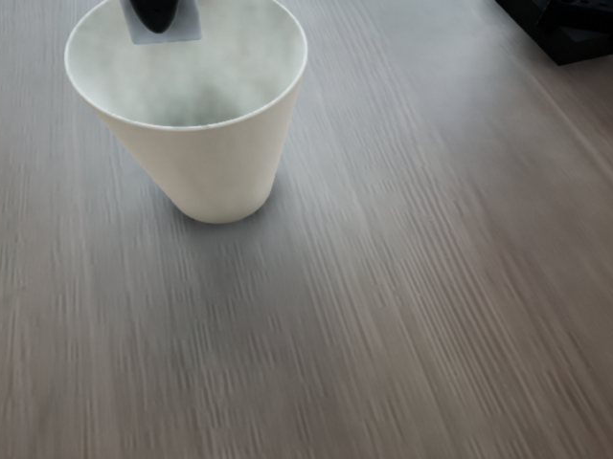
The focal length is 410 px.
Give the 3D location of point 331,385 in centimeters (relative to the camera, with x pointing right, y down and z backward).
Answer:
(0.9, 5.6, -14.5)

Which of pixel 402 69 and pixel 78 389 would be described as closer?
pixel 78 389

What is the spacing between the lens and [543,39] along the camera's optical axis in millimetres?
249

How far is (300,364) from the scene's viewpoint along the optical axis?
0.487 feet

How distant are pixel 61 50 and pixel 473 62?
0.770ft

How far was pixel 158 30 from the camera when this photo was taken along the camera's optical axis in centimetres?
10.8

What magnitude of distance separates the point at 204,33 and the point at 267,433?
0.148 m

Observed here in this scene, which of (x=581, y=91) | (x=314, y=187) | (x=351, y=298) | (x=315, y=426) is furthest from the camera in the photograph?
(x=581, y=91)

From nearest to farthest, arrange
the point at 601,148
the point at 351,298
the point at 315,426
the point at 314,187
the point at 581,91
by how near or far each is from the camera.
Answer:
the point at 315,426 → the point at 351,298 → the point at 314,187 → the point at 601,148 → the point at 581,91

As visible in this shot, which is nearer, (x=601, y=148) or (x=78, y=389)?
(x=78, y=389)

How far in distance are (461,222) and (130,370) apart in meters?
0.147

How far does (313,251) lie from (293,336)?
0.037 meters

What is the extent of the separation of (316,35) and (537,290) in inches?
7.37

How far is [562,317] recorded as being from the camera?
0.162m

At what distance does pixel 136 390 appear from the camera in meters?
0.142

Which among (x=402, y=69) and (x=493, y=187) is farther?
(x=402, y=69)

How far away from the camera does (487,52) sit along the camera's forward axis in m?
0.247

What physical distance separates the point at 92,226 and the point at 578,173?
9.09 inches

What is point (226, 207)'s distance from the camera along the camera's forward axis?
6.37 inches

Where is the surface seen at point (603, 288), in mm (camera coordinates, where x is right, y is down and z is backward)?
(127, 25, -169)

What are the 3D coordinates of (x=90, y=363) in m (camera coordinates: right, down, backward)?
(-0.076, 0.047, -0.146)

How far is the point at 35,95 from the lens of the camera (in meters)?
0.210

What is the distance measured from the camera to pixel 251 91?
173 mm
